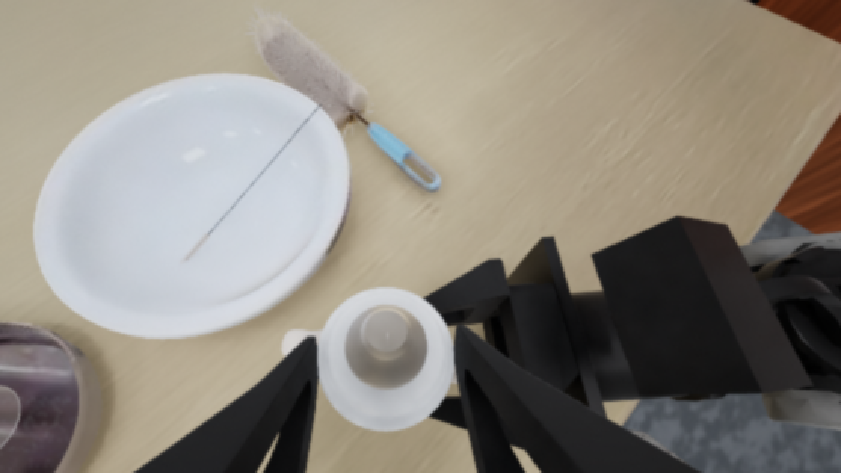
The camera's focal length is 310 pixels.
If we only count the gripper's forward direction, how far is the white round dish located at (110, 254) from the fingertips? I need it in mm. 110 mm
Work out how the tool tip must move in its own frame to touch the bottle brush located at (329, 89). I need it in mm. Left 42 mm, up 77 mm, forward 225 mm
Is the white round dish rightward of where the gripper currently is? Yes or no? No
